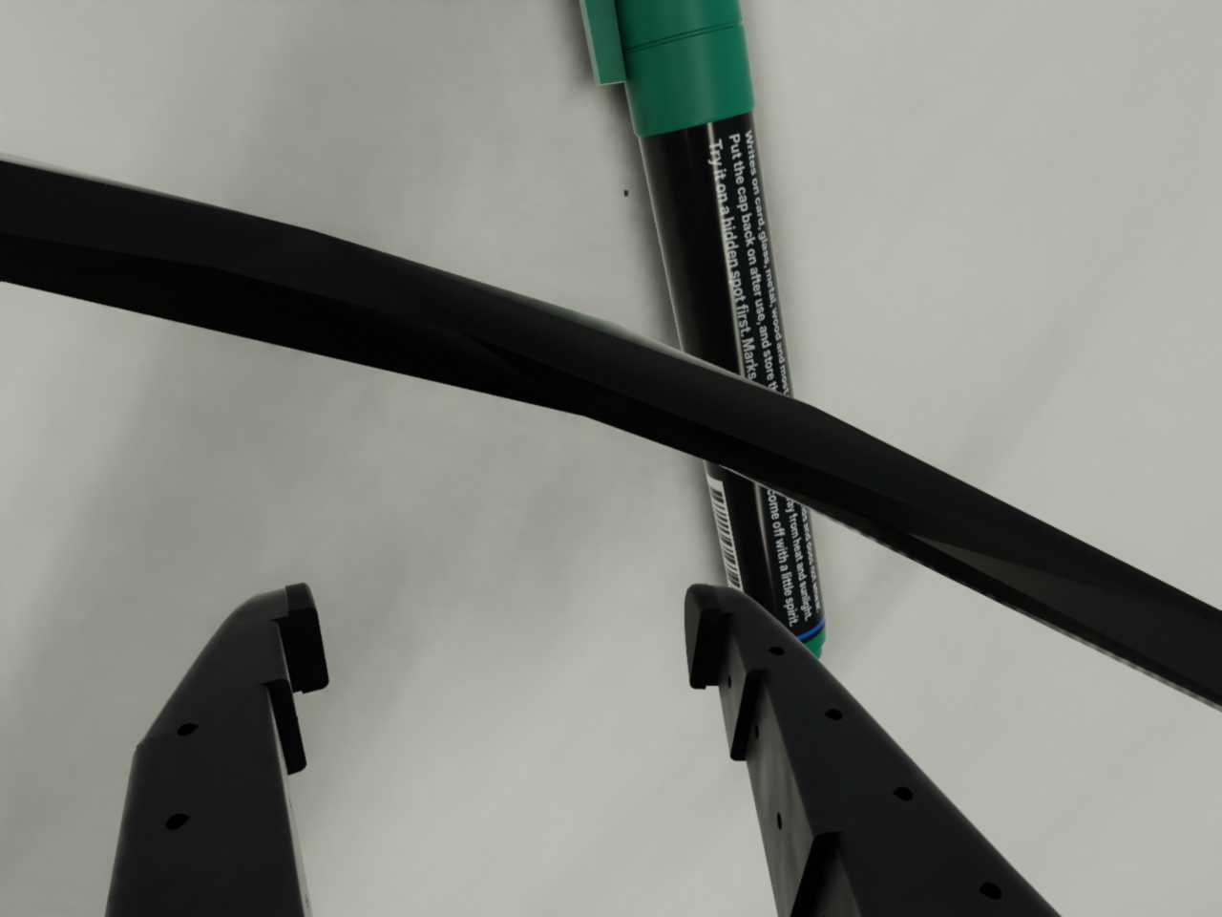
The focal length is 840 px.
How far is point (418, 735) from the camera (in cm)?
16.2
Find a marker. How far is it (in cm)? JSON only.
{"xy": [723, 228], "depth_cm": 11.9}
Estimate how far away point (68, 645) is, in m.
0.144
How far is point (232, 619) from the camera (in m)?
0.090
